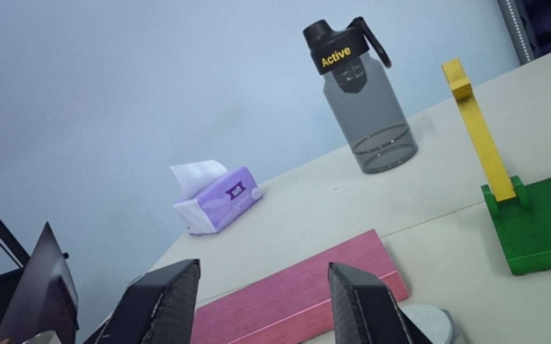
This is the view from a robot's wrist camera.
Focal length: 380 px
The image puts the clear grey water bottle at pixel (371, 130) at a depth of 18.3 inches.
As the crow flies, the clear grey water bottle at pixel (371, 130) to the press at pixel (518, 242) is 10.1 inches.
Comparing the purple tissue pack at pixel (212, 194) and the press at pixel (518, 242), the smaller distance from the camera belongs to the press.
